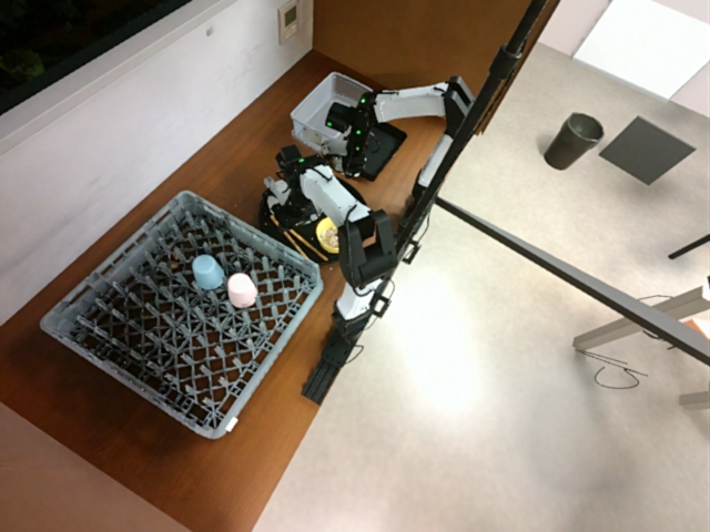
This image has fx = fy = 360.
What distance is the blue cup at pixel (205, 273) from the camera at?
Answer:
approximately 3.1 ft
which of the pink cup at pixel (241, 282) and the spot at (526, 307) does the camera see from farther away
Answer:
the spot at (526, 307)
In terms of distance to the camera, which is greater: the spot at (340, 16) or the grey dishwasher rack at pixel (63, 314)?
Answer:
the spot at (340, 16)
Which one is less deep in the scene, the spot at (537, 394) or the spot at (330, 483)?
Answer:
the spot at (330, 483)
